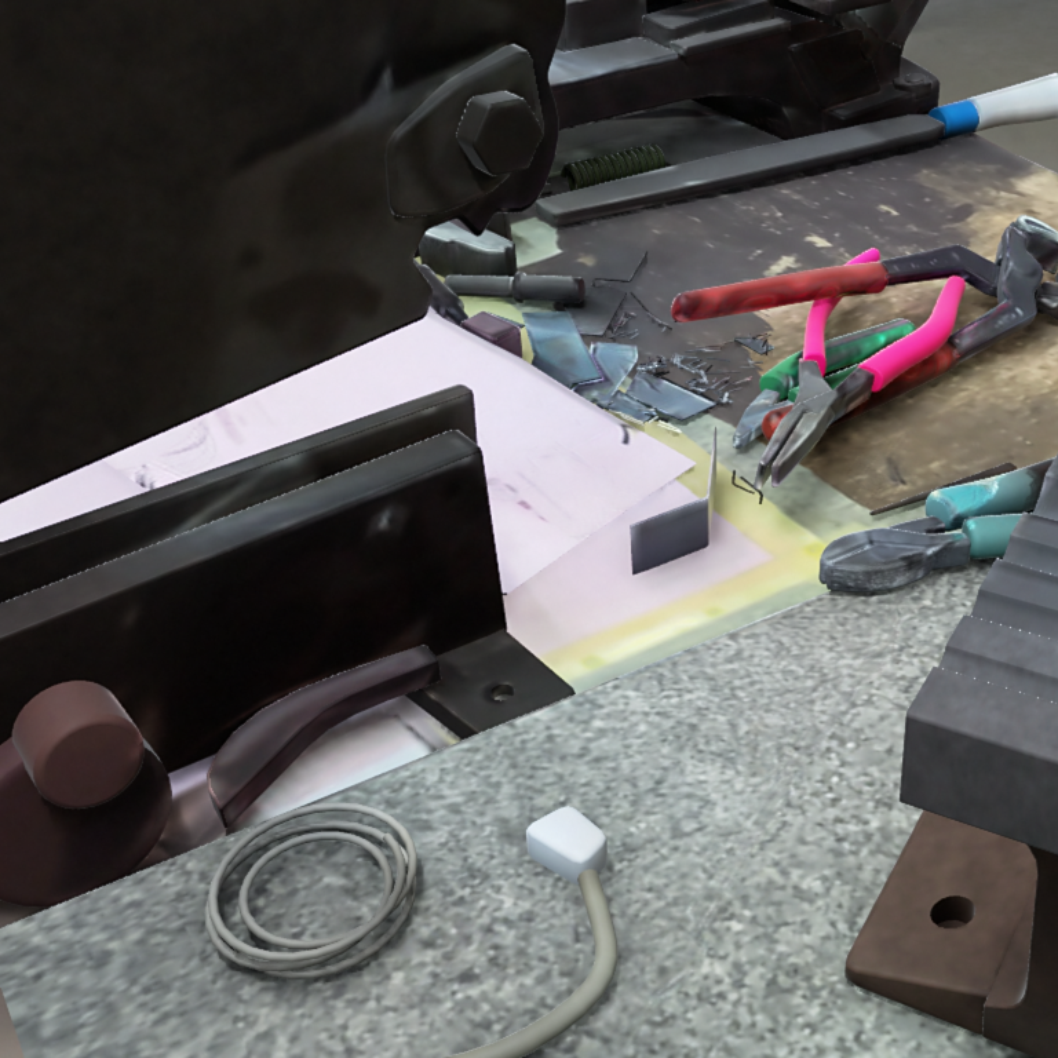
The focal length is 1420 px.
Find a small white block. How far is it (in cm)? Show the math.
Pixel: (569, 850)
Edges: (548, 869), (589, 819)
Apparent size = sqrt((589 - 548)^2 + (869 - 819)^2) = 65 px
Real size ≈ 1.5 cm
Depth = focal length * real size / apparent size = 1420 * 1.5 / 65 = 32.8 cm
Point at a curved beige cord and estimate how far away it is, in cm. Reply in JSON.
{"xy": [598, 916], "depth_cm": 33.0}
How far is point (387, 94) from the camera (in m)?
0.377
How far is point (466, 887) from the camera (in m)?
0.345
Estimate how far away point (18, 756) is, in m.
0.358
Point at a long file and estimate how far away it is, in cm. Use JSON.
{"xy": [966, 117], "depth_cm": 83.9}
